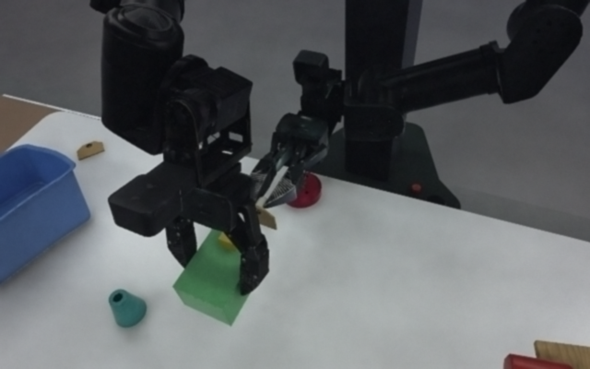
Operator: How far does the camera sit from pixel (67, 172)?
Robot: 717 mm
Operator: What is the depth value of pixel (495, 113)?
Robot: 2002 mm
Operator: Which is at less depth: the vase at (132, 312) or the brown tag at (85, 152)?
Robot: the vase
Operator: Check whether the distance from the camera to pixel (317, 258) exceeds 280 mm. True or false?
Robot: true
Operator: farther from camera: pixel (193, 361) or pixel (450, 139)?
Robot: pixel (450, 139)
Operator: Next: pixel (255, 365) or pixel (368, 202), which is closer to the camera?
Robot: pixel (255, 365)
